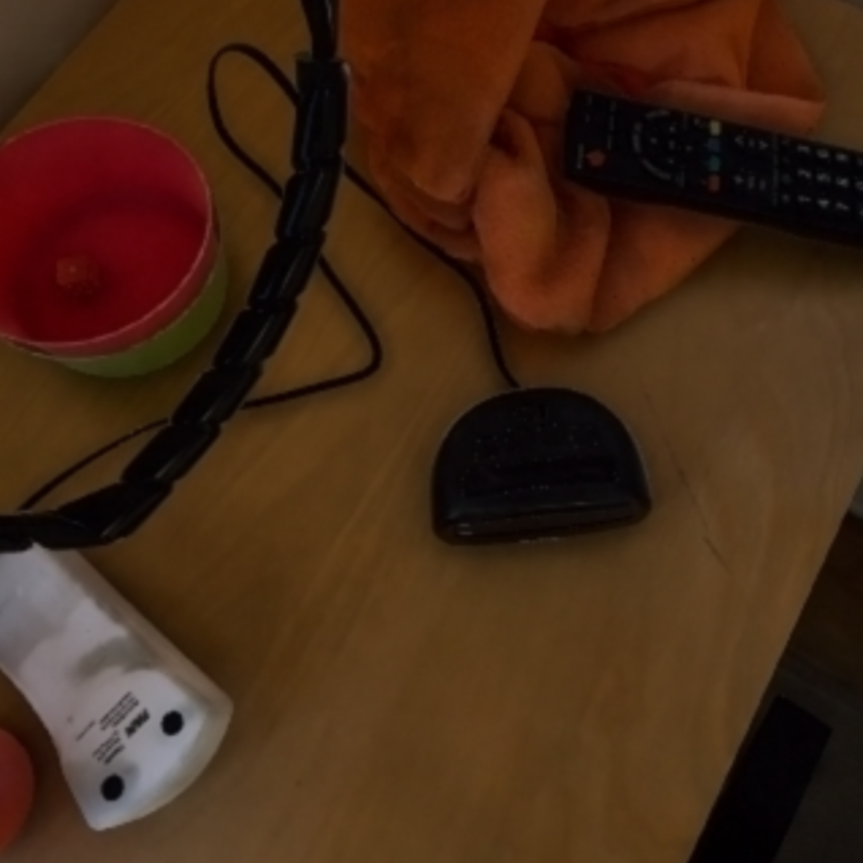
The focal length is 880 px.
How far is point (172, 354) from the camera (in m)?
0.42
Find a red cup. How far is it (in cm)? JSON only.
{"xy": [4, 801], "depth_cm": 33.4}
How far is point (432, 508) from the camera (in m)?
0.39
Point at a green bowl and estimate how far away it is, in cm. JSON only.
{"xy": [150, 354], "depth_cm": 40.9}
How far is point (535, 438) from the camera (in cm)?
39.1
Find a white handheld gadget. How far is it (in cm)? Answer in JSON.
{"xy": [128, 723], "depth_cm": 34.8}
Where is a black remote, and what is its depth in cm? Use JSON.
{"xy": [652, 166], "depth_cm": 42.3}
